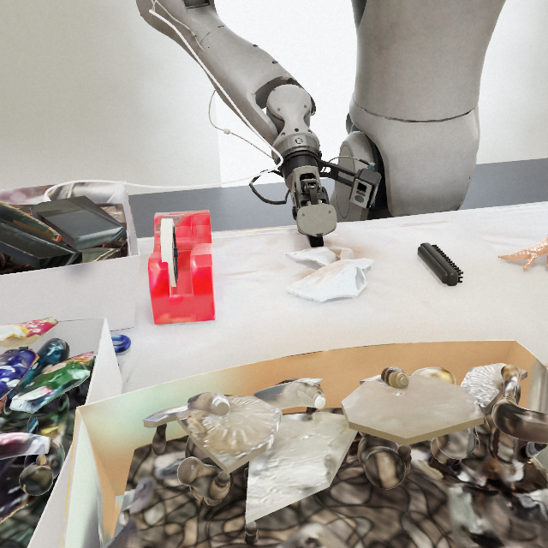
Query: For this photo, is the red tape dispenser seen at column 188, row 291 or the grey ridged ornament seen at column 215, row 414 closer to the camera?
Result: the grey ridged ornament
Query: Tell me which of the crumpled white sheet seen at column 325, row 284 and the spot at column 159, row 527 is more distant from the lens.
Result: the crumpled white sheet seen at column 325, row 284
Query: So how far away from us is the spot at column 337, row 539 in this picture? (in cm) Spell it out.
Result: forty centimetres
Query: Depth of the spot at column 55, row 514 from the viewer? (in cm) Spell it out.
Result: forty-two centimetres
